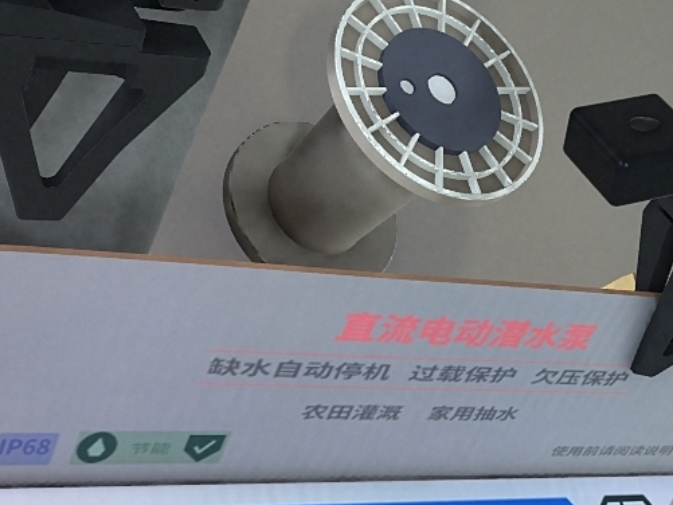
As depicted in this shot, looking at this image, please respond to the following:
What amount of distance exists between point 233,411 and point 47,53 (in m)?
0.213

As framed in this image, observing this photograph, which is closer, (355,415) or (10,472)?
(10,472)

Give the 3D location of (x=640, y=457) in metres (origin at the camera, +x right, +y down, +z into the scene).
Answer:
(0.152, 0.103, 0.662)

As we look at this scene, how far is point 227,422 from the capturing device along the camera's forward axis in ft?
1.741

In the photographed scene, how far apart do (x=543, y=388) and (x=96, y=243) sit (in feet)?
1.238

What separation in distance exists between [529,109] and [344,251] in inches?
8.59

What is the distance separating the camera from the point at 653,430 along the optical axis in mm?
651

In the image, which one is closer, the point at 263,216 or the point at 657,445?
the point at 657,445

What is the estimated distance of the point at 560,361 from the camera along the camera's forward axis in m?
0.589

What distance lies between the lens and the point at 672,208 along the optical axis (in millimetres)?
571

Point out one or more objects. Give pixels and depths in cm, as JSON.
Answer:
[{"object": "plastic spool", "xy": [313, 191], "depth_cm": 112.0}]

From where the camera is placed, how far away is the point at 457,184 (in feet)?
3.340

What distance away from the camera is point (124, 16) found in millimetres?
364

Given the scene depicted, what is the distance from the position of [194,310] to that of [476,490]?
0.633 ft

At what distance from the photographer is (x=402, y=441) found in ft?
1.907

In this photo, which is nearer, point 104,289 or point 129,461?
point 104,289

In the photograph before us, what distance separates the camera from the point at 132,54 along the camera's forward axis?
0.363 m

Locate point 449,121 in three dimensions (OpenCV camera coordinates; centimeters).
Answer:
(8.8, -10.2, 103.1)
